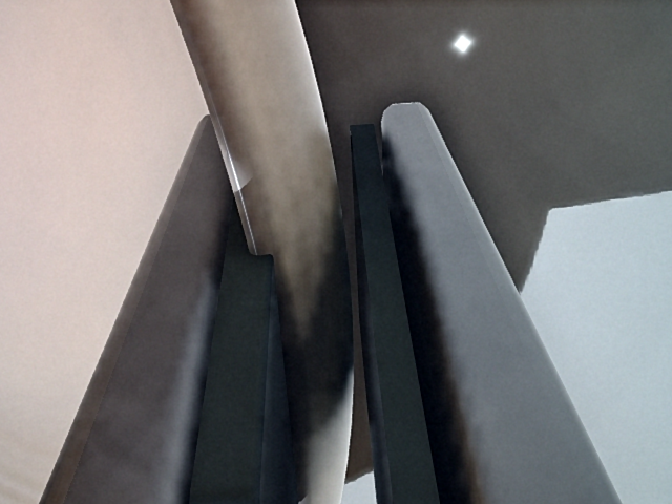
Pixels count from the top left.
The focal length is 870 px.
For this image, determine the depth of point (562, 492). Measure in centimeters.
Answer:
Around 4 centimetres.
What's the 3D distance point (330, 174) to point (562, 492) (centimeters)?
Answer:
Around 3 centimetres.
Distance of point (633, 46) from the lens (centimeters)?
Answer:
Around 7 centimetres.
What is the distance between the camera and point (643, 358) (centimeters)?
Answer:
Around 9 centimetres.
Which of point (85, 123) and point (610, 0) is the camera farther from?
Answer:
Point (85, 123).
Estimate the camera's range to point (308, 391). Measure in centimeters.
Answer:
Around 6 centimetres.
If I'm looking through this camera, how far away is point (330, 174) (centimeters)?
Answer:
Around 6 centimetres.
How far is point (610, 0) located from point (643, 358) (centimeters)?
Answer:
Around 4 centimetres.
